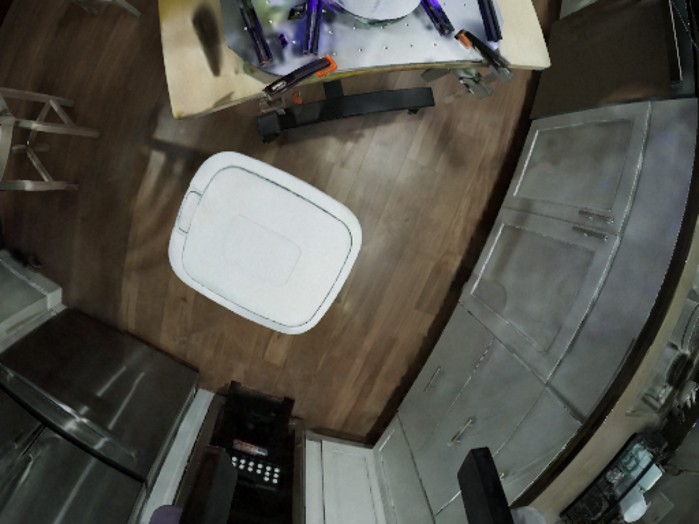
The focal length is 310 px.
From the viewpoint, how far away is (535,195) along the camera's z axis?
36.57 inches

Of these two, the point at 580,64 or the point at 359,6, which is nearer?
the point at 359,6

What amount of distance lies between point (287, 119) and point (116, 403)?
1.244 meters

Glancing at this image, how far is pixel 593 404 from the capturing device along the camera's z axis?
471 mm

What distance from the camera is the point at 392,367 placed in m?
1.393

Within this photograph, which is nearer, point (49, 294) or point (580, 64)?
point (580, 64)

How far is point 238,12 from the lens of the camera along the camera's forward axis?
1.108 feet

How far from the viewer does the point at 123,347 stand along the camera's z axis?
3.653 ft

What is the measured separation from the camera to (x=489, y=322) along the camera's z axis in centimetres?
95.5

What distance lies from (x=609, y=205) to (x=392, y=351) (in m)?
1.075

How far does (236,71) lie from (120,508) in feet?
3.674

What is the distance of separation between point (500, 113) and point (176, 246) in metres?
1.324

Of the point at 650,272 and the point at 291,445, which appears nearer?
the point at 650,272

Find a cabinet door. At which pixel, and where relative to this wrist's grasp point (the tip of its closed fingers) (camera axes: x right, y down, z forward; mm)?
(561, 167), offset (715, -389, 719)

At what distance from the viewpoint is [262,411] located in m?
1.240

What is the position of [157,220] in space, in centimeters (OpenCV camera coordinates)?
(-80.9, -17.6, 110.8)

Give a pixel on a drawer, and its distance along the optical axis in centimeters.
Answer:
(533,452), 55.7 centimeters

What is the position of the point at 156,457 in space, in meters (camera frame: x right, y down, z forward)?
(-0.655, 0.665, 0.742)

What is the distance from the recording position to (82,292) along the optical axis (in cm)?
114.2
